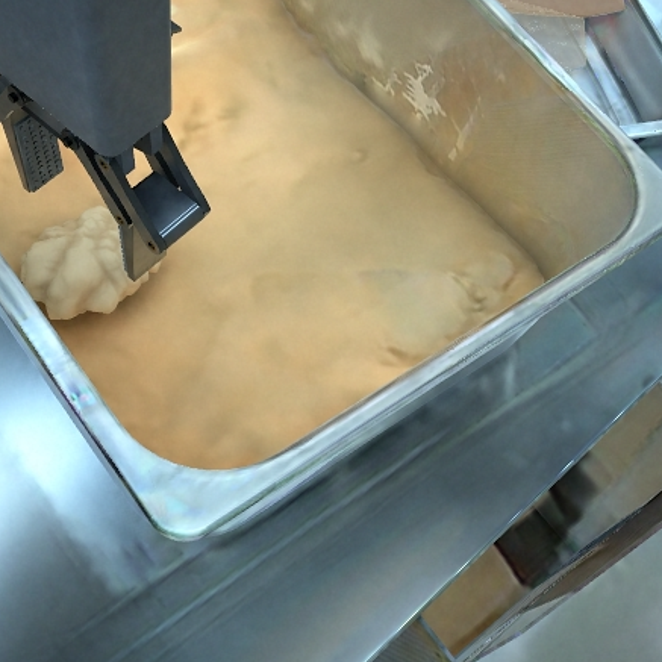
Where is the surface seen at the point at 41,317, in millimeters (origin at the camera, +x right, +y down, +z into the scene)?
(-121, -6, 441)

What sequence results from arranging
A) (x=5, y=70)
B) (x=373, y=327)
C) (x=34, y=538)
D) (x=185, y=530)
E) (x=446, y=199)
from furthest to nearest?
1. (x=446, y=199)
2. (x=373, y=327)
3. (x=34, y=538)
4. (x=5, y=70)
5. (x=185, y=530)

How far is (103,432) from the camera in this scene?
0.421 meters

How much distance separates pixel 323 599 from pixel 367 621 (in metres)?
0.026

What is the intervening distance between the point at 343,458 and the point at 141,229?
0.637 ft

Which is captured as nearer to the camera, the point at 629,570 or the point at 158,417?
the point at 158,417

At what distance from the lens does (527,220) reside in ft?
2.055

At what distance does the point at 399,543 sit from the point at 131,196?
246 millimetres

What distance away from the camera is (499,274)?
0.625 m

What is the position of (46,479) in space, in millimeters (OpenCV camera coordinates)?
(-151, 79, 559)

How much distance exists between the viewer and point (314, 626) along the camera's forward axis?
547 mm

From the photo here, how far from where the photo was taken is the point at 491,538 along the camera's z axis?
589 millimetres

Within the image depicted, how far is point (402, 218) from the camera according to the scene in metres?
0.639

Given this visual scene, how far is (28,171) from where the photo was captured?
542mm

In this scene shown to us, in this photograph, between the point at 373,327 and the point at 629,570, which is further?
the point at 629,570

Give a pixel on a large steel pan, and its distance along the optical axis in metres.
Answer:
[449, 76], 0.629 metres

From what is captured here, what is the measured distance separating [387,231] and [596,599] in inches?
40.66

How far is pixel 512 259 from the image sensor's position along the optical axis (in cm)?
63.2
